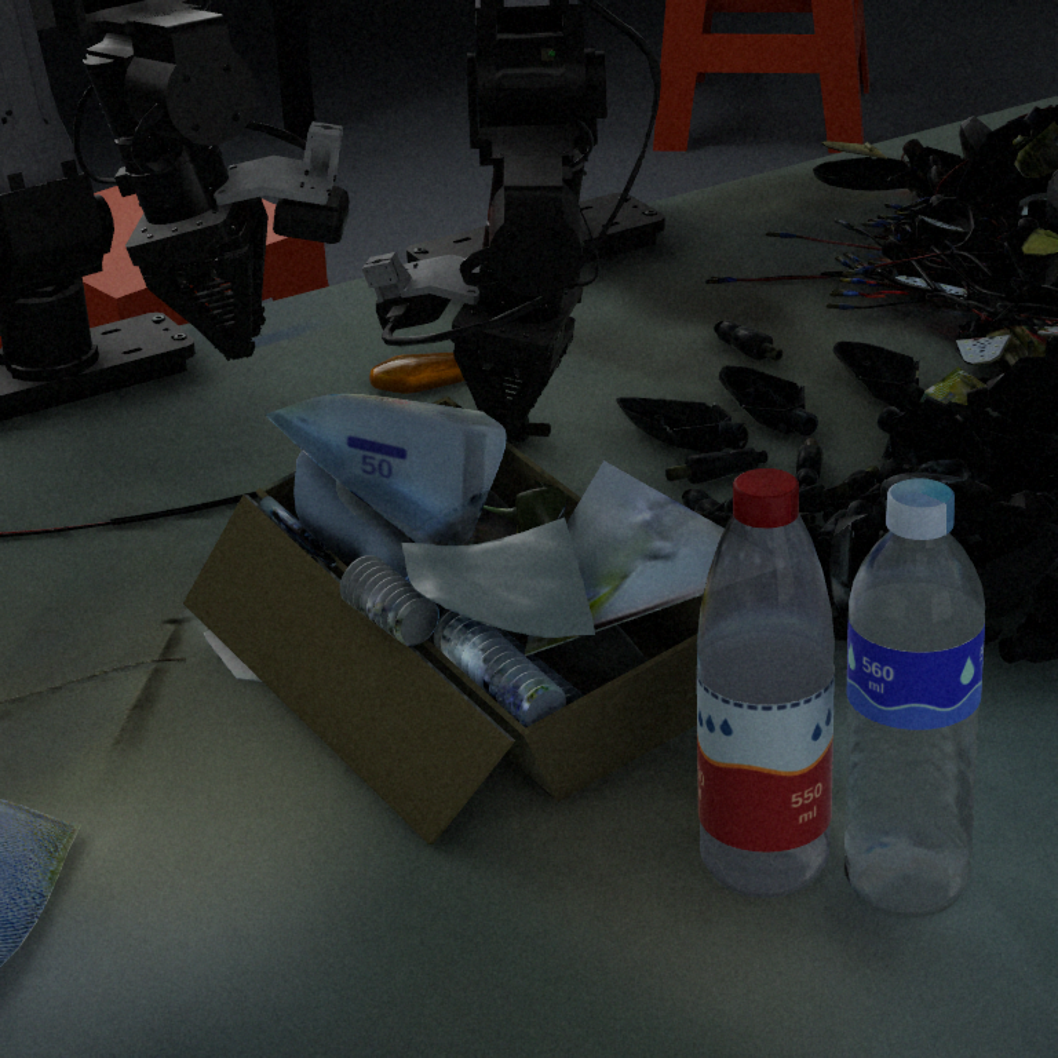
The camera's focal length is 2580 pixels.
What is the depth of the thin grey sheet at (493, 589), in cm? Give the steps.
Actual size ≈ 8.1 cm
Opposite edges: (429, 599), (581, 576)
Apparent size = √((581 − 429)² + (599 − 576)²) = 154 px
Distance from the camera = focal length × actual size / apparent size = 2580 × 8.1 / 154 = 135.7 cm
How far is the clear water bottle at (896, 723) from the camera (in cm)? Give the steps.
Actual size ≈ 6.2 cm
Opposite edges: (847, 721), (977, 727)
Apparent size = √((977 − 847)² + (727 − 721)²) = 130 px
Distance from the camera = focal length × actual size / apparent size = 2580 × 6.2 / 130 = 123.0 cm
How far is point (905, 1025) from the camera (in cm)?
120.2
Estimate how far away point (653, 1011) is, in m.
1.22
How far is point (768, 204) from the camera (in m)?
2.09
